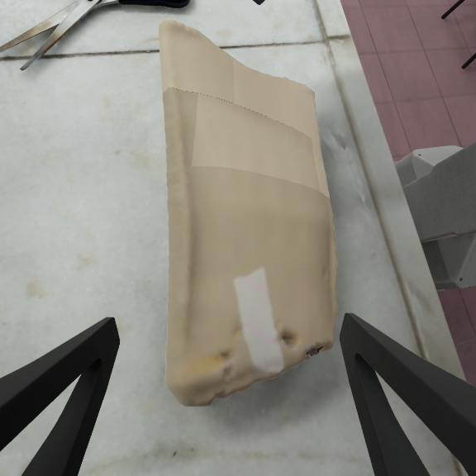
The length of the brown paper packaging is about 0.16 meters.
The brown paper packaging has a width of 0.11 meters.
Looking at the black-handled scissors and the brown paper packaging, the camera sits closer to the brown paper packaging.
